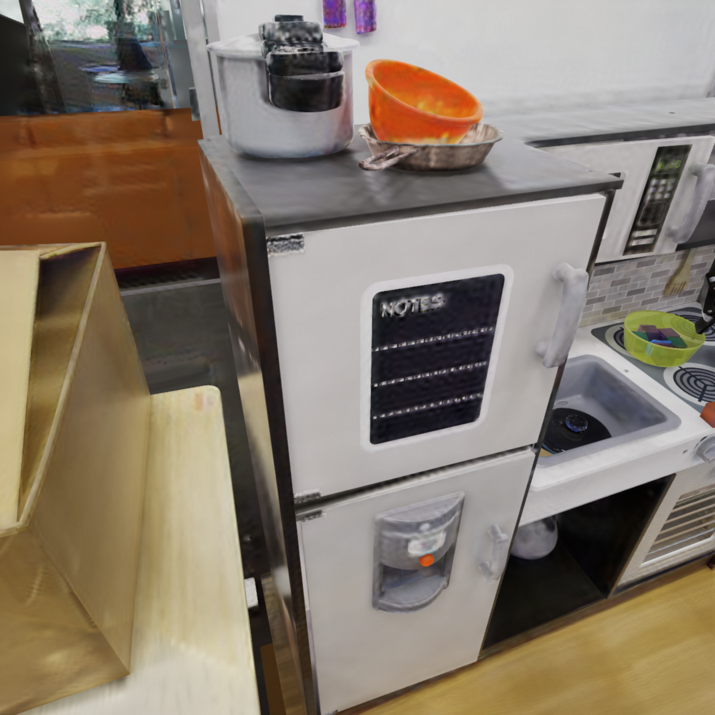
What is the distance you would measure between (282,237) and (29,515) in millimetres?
302

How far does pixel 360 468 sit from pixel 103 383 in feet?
1.320

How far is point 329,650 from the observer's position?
68.8cm

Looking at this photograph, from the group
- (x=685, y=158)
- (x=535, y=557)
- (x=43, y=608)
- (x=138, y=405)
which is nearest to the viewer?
(x=43, y=608)

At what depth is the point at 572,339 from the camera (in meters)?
0.447

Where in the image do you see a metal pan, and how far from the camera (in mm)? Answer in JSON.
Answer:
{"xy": [434, 162], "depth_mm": 421}

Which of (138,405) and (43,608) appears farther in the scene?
(138,405)

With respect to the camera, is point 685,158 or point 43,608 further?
point 685,158

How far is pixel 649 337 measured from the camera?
858 millimetres

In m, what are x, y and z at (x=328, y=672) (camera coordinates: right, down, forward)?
(-0.042, 0.450, 0.724)

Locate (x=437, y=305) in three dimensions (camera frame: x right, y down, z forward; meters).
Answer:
(0.066, -0.043, 0.417)

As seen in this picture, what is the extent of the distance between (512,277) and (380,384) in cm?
14.4

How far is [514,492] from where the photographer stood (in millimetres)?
612

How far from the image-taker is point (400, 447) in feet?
1.646

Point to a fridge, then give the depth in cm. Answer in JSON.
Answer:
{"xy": [421, 585], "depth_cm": 65.2}

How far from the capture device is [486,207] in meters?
0.387

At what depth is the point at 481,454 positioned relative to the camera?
548mm

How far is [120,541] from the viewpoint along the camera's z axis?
0.650 m

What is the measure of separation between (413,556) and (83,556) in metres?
0.345
